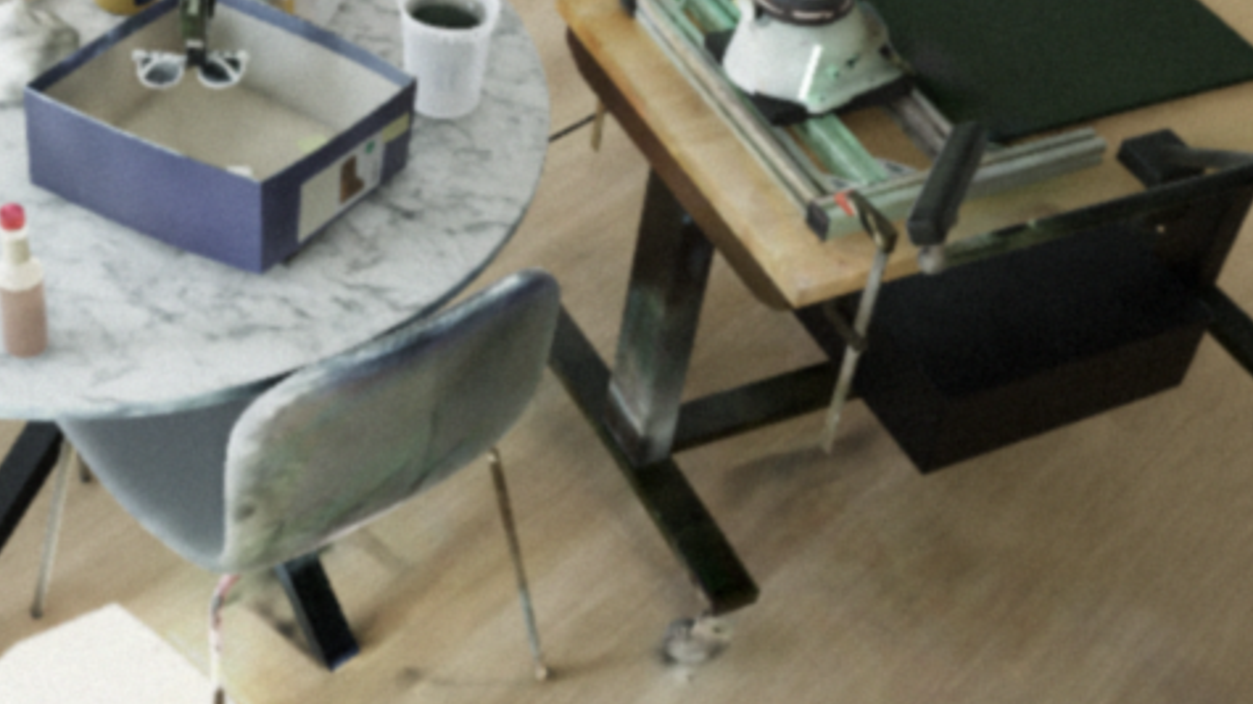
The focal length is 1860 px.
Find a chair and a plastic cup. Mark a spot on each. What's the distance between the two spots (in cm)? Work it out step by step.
Chair: pixel (180, 465), depth ≈ 212.8 cm
Plastic cup: pixel (447, 75), depth ≈ 212.4 cm
Difference across the image ≈ 54.2 cm
Depth difference = 212.8 − 212.4 = 0.4 cm
Straight-line distance = √(difference across the image² + depth difference²) = √(54.2² + 0.4²) = 54.2 cm
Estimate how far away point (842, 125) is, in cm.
224.5
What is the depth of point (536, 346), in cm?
203.7
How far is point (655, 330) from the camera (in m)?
2.461
